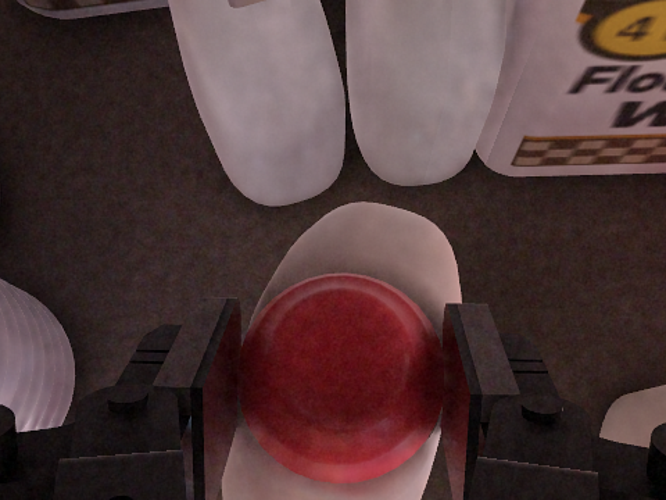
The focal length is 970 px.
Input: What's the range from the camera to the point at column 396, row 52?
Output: 31.3 cm
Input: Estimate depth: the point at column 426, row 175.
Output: 41.6 cm
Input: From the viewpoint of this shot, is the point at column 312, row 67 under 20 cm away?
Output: no
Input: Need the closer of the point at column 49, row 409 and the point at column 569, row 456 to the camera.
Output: the point at column 569, row 456
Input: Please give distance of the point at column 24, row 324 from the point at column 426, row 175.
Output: 17.4 cm
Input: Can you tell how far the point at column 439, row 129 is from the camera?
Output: 35.6 cm
